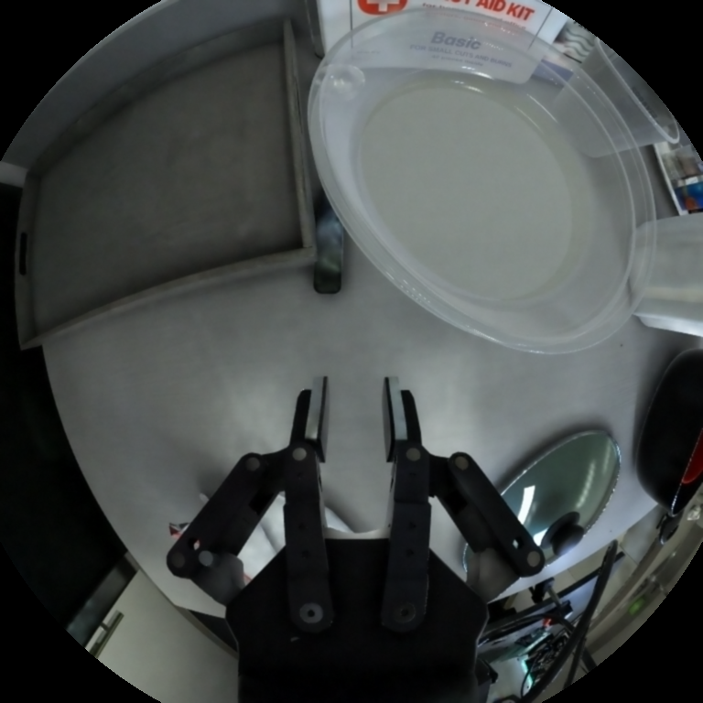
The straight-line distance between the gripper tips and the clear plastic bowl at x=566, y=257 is 0.20 m.
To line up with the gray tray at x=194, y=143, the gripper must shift left.
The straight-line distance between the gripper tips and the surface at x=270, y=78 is 0.28 m.
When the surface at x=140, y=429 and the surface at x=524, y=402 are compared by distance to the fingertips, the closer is the surface at x=524, y=402.
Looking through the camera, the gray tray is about 0.16 m away.
